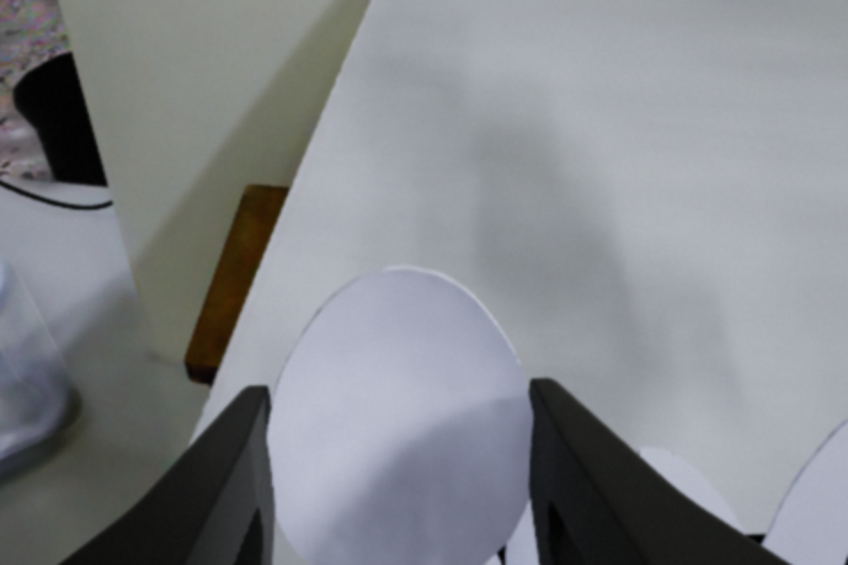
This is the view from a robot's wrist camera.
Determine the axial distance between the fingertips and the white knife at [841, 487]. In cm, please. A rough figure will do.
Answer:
roughly 5 cm
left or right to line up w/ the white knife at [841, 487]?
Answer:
right
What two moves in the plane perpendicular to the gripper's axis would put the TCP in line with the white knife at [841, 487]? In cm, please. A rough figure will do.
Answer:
right: 9 cm, down: 6 cm
